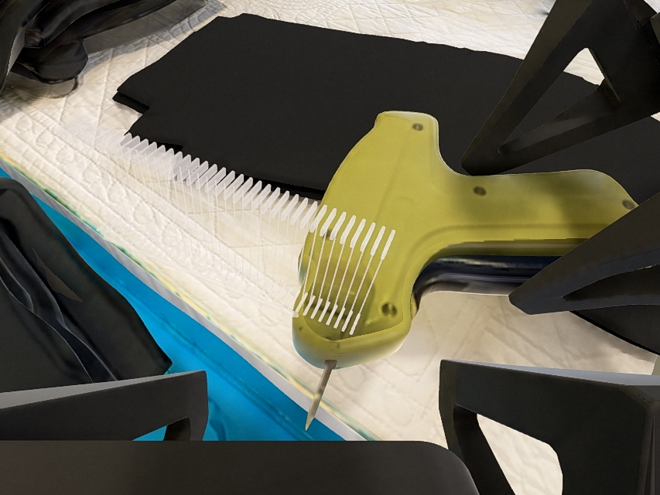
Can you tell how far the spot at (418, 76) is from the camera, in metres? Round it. 0.38 metres.
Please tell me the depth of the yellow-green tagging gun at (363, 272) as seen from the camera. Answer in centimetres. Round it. 15 centimetres.
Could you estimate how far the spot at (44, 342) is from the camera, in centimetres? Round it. 23 centimetres.
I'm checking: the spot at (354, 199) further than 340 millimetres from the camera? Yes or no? No.
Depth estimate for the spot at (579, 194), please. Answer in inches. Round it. 7 inches.
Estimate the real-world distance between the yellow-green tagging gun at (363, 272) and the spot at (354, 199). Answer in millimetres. 32 millimetres.
